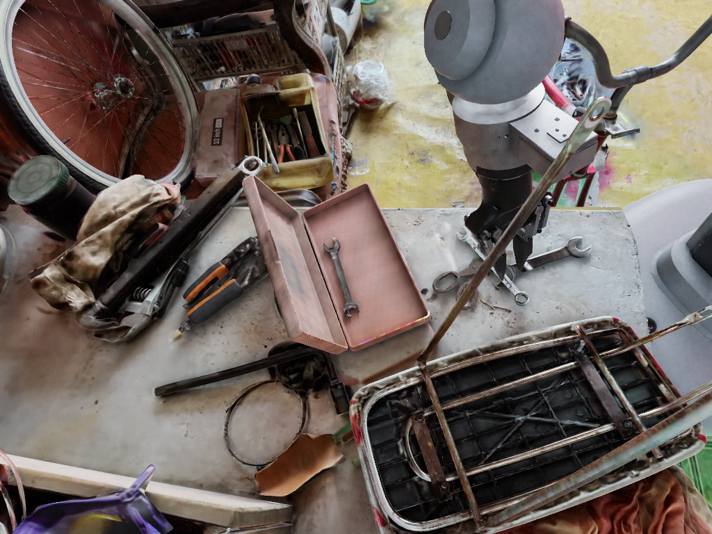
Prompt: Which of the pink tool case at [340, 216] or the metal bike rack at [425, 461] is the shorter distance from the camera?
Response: metal bike rack

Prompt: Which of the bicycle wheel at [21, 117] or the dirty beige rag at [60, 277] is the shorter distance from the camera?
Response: dirty beige rag

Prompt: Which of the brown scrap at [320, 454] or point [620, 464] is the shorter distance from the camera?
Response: point [620, 464]

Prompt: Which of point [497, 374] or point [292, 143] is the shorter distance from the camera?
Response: point [497, 374]

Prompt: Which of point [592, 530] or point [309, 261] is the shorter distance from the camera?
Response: point [592, 530]

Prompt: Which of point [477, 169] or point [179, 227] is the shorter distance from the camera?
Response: point [477, 169]

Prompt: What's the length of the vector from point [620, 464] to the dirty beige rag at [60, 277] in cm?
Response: 71.7

